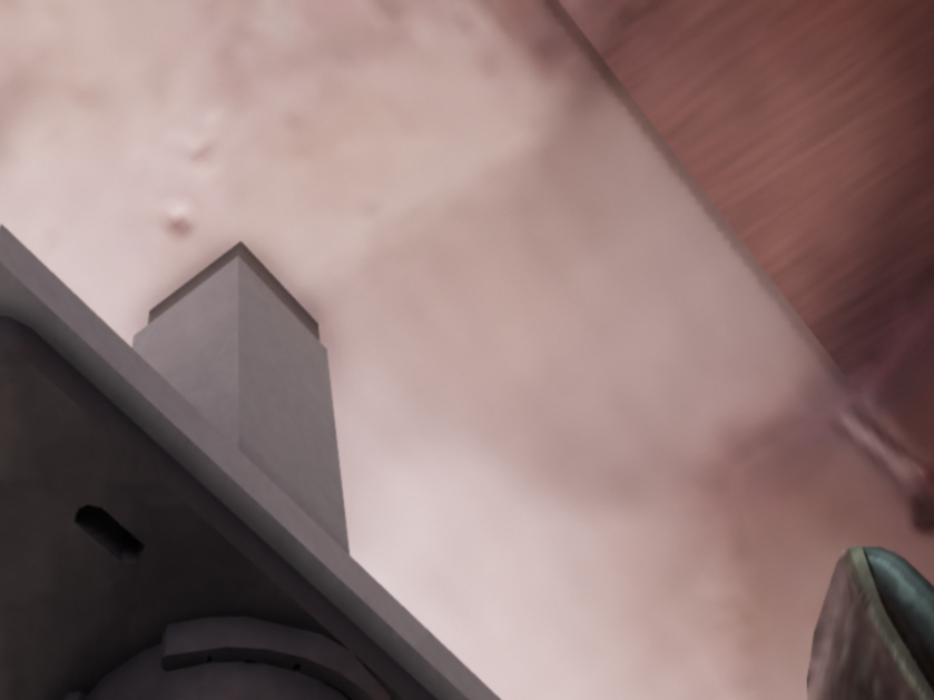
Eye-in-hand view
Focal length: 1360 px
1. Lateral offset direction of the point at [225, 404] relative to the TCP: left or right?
left
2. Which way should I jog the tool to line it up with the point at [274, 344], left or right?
left
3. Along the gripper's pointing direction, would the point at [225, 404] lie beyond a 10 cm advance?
yes
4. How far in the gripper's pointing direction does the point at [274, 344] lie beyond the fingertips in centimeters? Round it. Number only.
24
